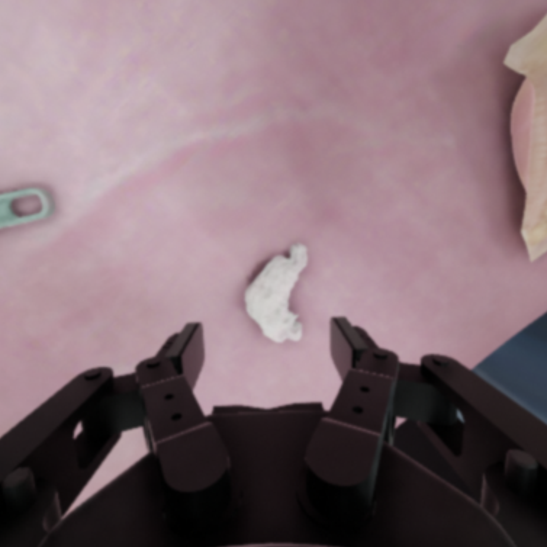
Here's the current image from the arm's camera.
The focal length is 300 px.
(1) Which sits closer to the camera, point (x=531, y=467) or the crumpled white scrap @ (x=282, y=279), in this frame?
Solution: Point (x=531, y=467)
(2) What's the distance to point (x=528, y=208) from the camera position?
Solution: About 7.9 in
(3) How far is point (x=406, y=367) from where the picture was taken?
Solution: About 4.4 in
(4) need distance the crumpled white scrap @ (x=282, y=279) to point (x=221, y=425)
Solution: About 5.4 in
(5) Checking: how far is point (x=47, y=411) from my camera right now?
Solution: About 3.3 in
